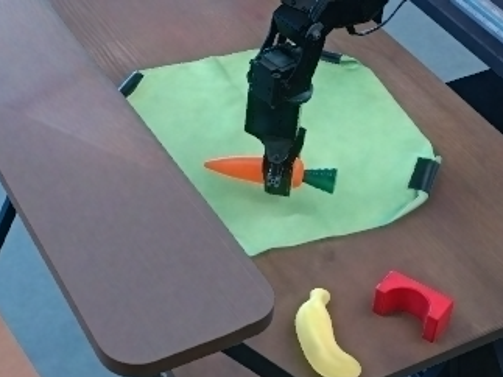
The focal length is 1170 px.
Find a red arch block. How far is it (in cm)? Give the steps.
Position in the image: (393, 292)
Edge pixels: (376, 288), (448, 324)
Size in pixels = √((448 − 376)² + (324 − 288)²) = 80 px
True size ≈ 6.8 cm
Depth = focal length × true size / size in pixels = 1170 × 6.8 / 80 = 99.5 cm
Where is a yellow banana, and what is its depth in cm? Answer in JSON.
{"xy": [307, 327], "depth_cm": 95.2}
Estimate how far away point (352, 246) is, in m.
1.059
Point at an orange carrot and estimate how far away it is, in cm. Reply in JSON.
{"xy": [249, 169], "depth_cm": 107.0}
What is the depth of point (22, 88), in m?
1.004
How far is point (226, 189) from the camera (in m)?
1.109
